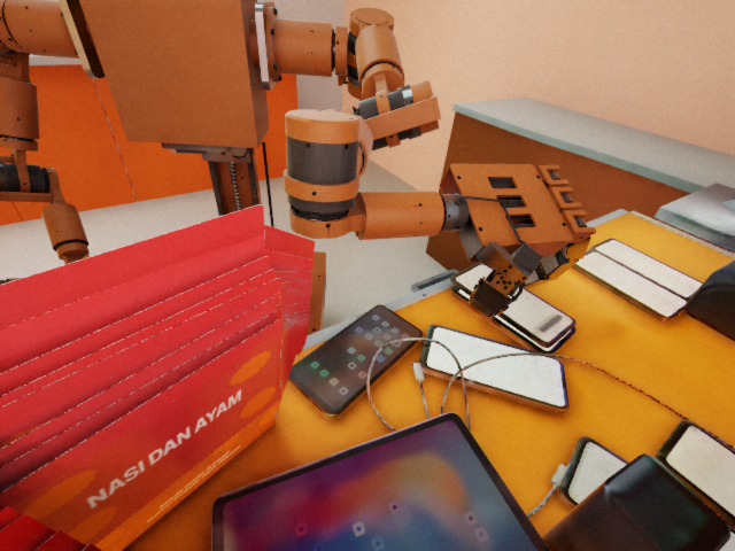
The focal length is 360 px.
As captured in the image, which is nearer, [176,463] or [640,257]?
[176,463]

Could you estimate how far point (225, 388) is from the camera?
25.4cm

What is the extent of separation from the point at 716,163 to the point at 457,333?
1.345 meters

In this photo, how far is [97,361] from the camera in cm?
17.1

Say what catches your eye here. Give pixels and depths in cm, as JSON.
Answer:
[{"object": "black phone", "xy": [339, 383], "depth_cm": 41.1}]

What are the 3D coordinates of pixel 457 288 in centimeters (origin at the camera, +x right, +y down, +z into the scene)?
(14.1, 2.1, 55.9)

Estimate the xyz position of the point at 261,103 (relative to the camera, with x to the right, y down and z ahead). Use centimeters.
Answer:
(-25.8, -41.6, 86.6)

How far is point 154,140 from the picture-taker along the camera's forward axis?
0.824 metres

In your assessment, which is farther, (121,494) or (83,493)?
(121,494)

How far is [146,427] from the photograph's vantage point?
208mm

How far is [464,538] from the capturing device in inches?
10.66

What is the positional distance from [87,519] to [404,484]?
22.3cm

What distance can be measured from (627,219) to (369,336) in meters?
0.717

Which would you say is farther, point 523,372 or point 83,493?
point 523,372

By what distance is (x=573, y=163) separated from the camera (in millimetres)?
1290

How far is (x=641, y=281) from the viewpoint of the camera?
61.0 cm

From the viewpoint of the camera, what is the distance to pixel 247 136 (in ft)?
2.712

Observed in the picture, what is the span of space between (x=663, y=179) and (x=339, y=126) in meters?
1.221
